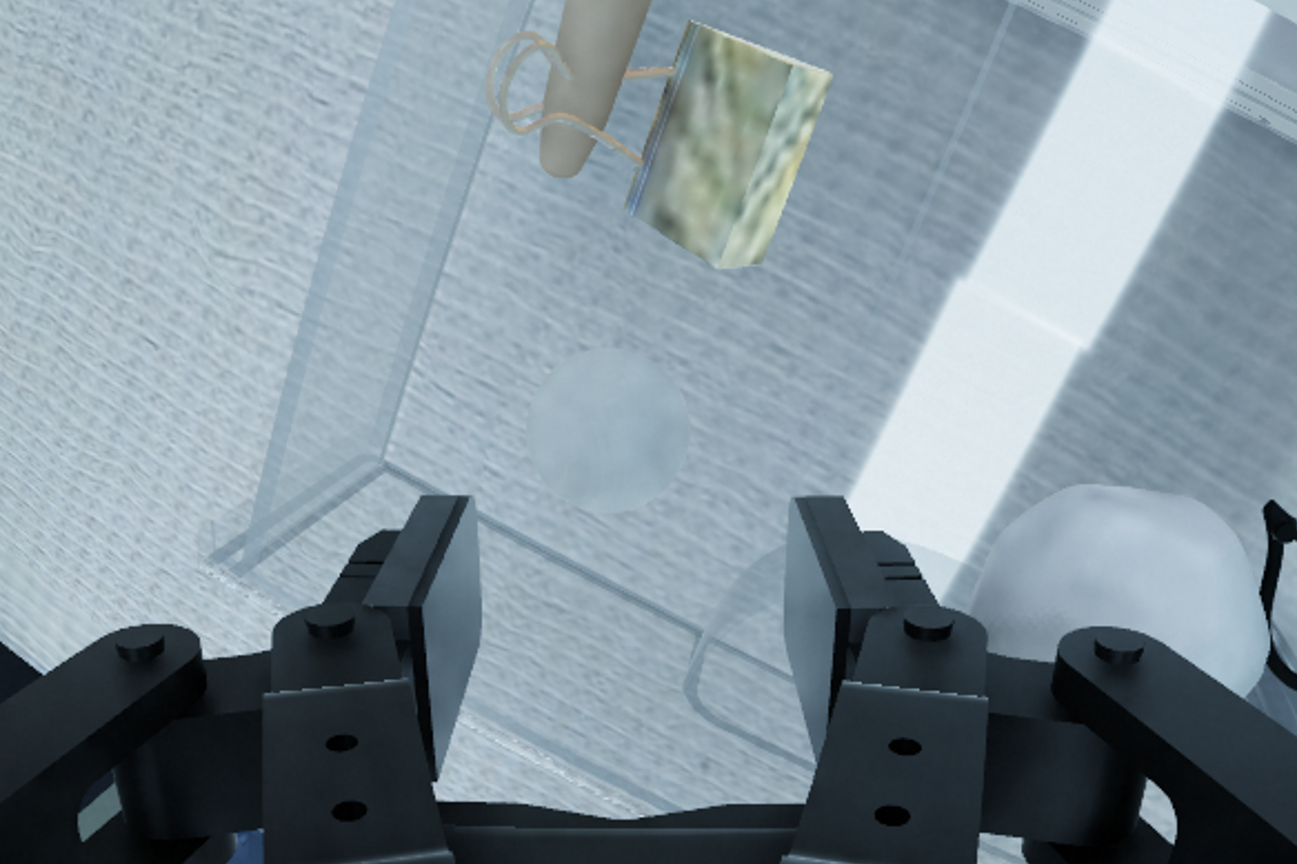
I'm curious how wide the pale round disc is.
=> About 24mm
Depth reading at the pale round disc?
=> About 168mm
